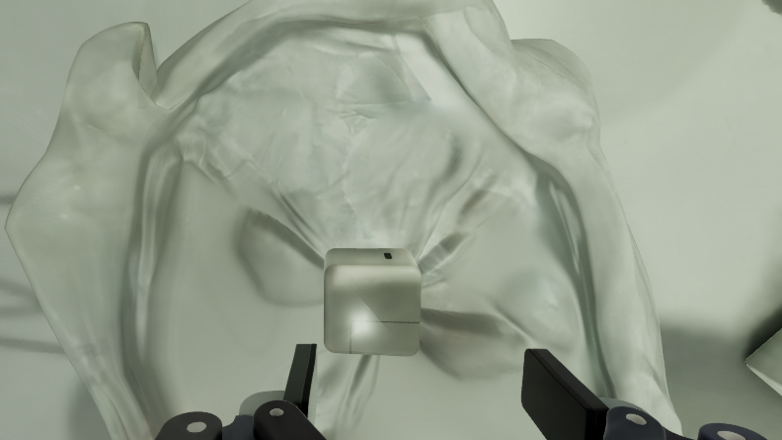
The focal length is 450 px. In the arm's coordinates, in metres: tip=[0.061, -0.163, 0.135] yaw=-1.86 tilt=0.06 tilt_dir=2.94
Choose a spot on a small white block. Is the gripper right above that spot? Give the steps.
Small white block: at (365, 289)
Going straight down, the gripper lands at: (399, 312)
Gap right in the picture ≈ -0.016 m
Gap up in the picture ≈ 0.011 m
Picture right, in the arm's axes = (cos(yaw), sin(yaw)) = (cos(-1.86), sin(-1.86)) = (-0.285, -0.958)
Picture up, in the arm's axes = (-sin(yaw), cos(yaw)) = (0.958, -0.285)
Move = gap right * picture right + gap up * picture up = -0.016 * (-0.285, -0.958) + 0.011 * (0.958, -0.285) = (0.015, 0.012) m
Goal = tip + move = (0.061, -0.163) + (0.015, 0.012) = (0.076, -0.151) m
Length of the move = sqrt(0.015^2 + 0.012^2) = 0.019 m
Lined up (within 0.02 m)? 0.019 < 0.02, so yes
